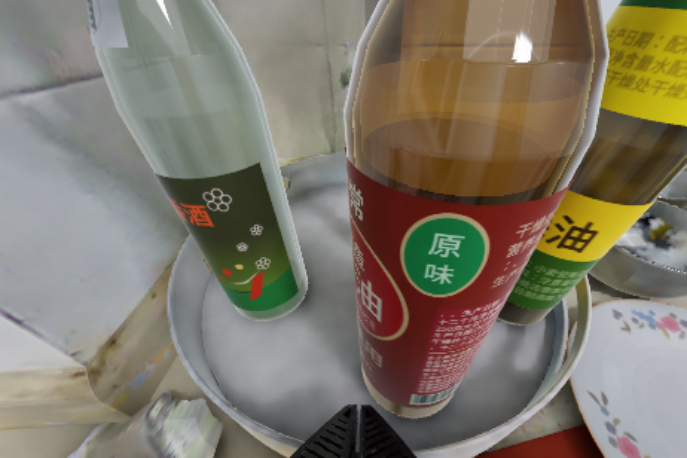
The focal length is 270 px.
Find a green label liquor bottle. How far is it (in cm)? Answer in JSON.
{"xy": [185, 104], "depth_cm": 9.9}
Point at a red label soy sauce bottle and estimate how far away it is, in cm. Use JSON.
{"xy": [475, 182], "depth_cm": 5.0}
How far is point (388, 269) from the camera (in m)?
0.074
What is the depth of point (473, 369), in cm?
17.0
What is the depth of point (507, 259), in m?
0.065
